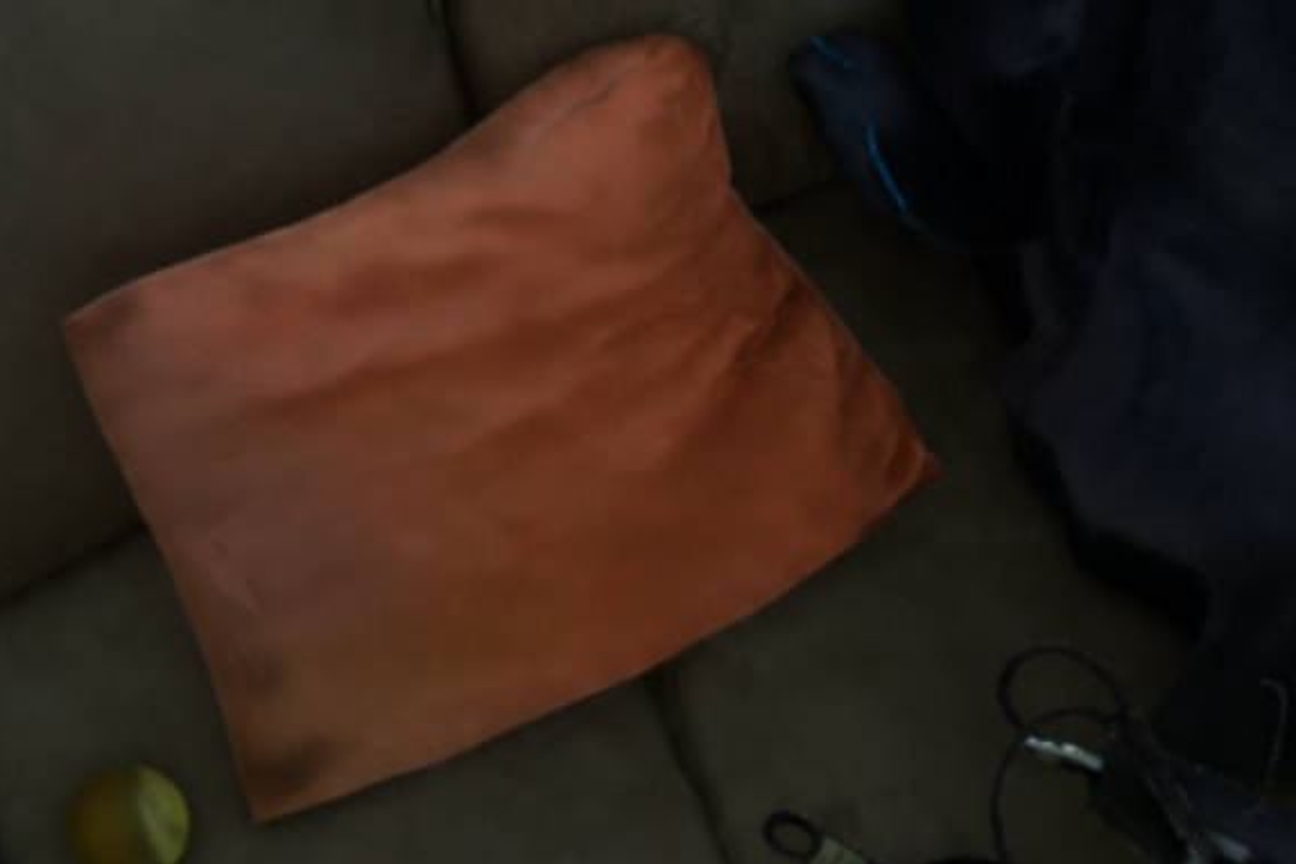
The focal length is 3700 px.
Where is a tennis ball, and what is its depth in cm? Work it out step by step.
Location: (118, 844)
Edges: (65, 825), (187, 825)
Apparent span = 187 - 65 = 122 px
True span ~ 6.4 cm
Distance = focal length * true span / apparent span = 3700 * 6.4 / 122 = 194.1 cm
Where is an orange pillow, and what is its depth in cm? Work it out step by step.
Location: (532, 428)
Edges: (176, 584), (798, 267)
Apparent span = sqrt((798 - 176)**2 + (584 - 267)**2) = 698 px
True span ~ 36.4 cm
Distance = focal length * true span / apparent span = 3700 * 36.4 / 698 = 193.0 cm
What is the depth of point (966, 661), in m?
2.036
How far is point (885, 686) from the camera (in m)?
2.033
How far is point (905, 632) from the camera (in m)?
2.037
